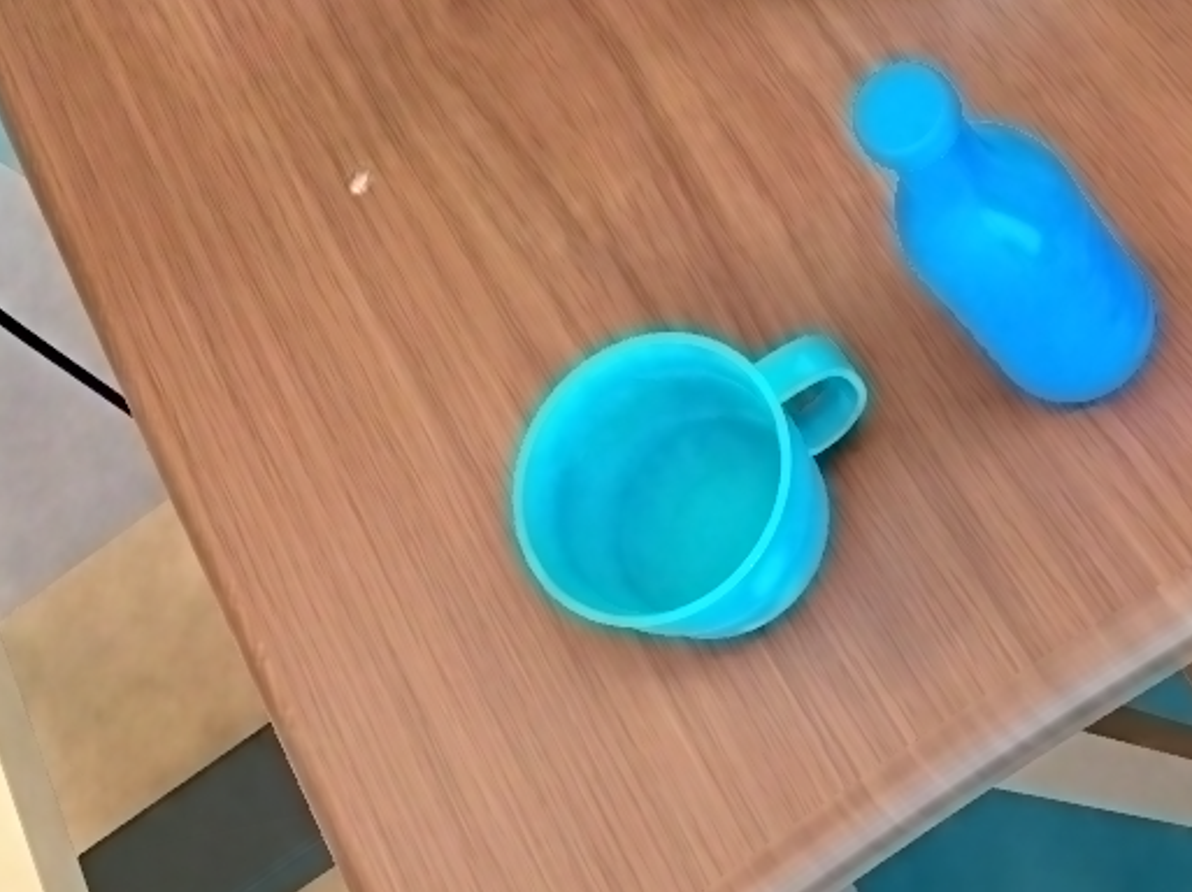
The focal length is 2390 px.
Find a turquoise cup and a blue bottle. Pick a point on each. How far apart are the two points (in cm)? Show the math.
Turquoise cup: pixel (647, 500), depth ≈ 49.6 cm
Blue bottle: pixel (1065, 344), depth ≈ 43.9 cm
Difference in the image plane ≈ 8.3 cm
Depth difference = 49.6 - 43.9 = 5.7 cm
Total distance = √(difference in the image plane² + depth difference²) = √(8.3² + 5.7²) = 10.1 cm
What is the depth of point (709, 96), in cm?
53.0
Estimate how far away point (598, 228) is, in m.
0.53
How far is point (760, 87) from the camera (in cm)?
52.5
